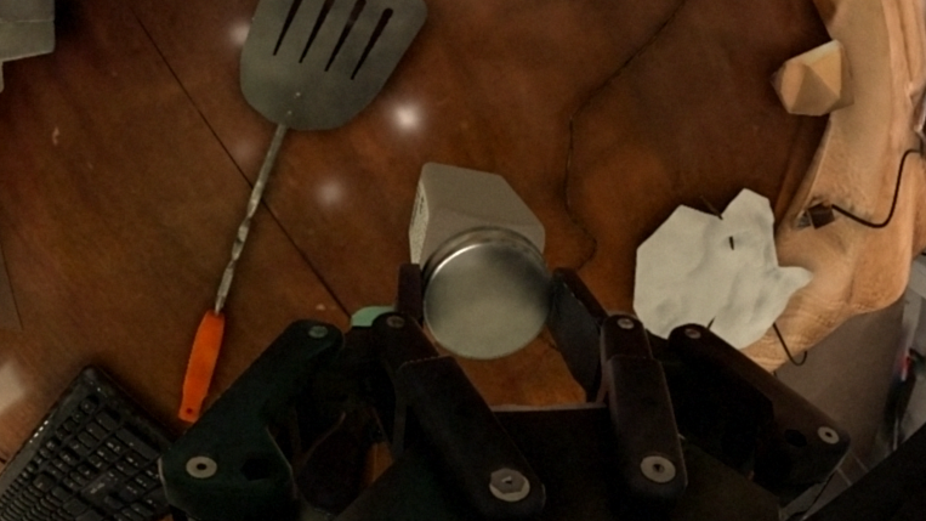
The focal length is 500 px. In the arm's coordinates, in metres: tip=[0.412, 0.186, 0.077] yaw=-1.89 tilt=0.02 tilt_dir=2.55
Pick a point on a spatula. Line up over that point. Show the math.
Spatula: at (323, 106)
Spot straight below the gripper: (457, 203)
Gap right in the picture ≈ -0.069 m
Gap up in the picture ≈ 0.046 m
Picture right, in the arm's axes = (cos(yaw), sin(yaw)) = (cos(-1.89), sin(-1.89)) = (-0.314, -0.949)
Picture up, in the arm's axes = (-sin(yaw), cos(yaw)) = (0.949, -0.314)
Move = gap right × picture right + gap up × picture up = -0.069 × (-0.314, -0.949) + 0.046 × (0.949, -0.314) = (0.065, 0.051) m
Target = tip + move = (0.412, 0.186) + (0.065, 0.051) = (0.477, 0.237) m
Distance to move = √(0.065² + 0.051²) = 0.083 m
Lined up before the move (within 0.02 m)? 0.083 ≥ 0.02, so no
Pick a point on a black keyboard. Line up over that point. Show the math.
Black keyboard: at (102, 480)
Spot straight below the gripper: (457, 203)
Gap right in the picture ≈ -0.273 m
Gap up in the picture ≈ -0.254 m
Picture right, in the arm's axes = (cos(yaw), sin(yaw)) = (cos(-1.89), sin(-1.89)) = (-0.314, -0.949)
Picture up, in the arm's axes = (-sin(yaw), cos(yaw)) = (0.949, -0.314)
Move = gap right × picture right + gap up × picture up = -0.273 × (-0.314, -0.949) + (-0.254) × (0.949, -0.314) = (-0.155, 0.339) m
Target = tip + move = (0.412, 0.186) + (-0.155, 0.339) = (0.257, 0.525) m
Distance to move = √((-0.155)² + 0.339²) = 0.373 m
Lined up before the move (within 0.02 m)? 0.373 ≥ 0.02, so no
